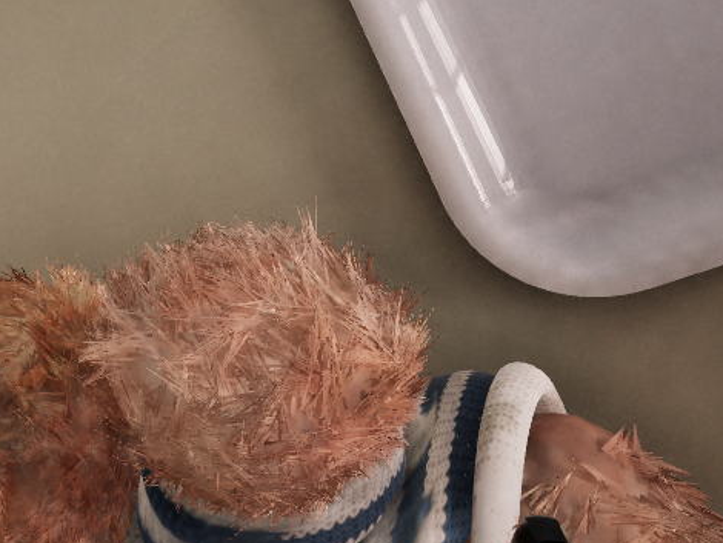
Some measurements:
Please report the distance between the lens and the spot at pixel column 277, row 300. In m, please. I'd say 0.140 m.
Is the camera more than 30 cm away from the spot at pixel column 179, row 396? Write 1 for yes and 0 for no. 0
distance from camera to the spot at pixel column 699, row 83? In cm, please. Somewhere near 21.3 cm.
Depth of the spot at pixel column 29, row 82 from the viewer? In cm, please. 25.5 cm or so.
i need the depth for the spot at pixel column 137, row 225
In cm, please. Estimated at 26.2 cm.
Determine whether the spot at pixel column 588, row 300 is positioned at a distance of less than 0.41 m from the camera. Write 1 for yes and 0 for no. 1
